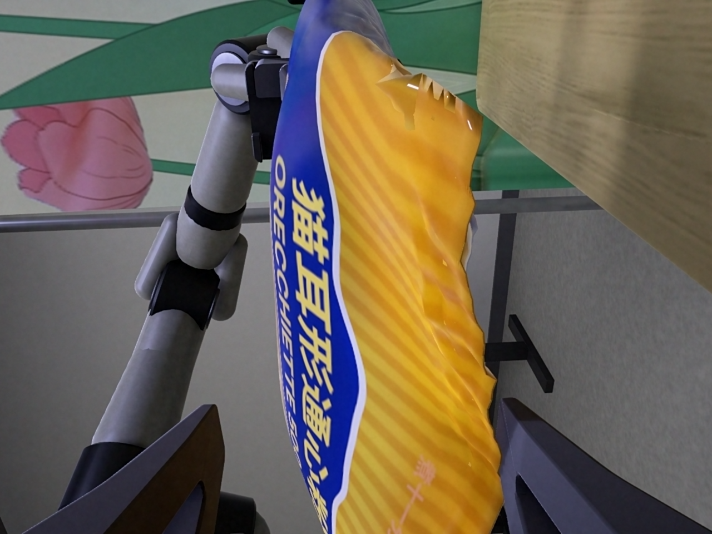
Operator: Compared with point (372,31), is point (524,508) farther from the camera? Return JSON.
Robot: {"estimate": false}
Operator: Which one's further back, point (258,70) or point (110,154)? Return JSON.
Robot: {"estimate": "point (110,154)"}
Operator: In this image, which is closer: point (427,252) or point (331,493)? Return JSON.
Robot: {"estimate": "point (427,252)"}
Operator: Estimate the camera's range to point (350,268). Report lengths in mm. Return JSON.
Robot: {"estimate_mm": 133}
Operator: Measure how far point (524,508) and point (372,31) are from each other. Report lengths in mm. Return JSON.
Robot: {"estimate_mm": 113}
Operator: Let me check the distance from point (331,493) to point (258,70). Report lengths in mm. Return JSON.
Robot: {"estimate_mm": 260}
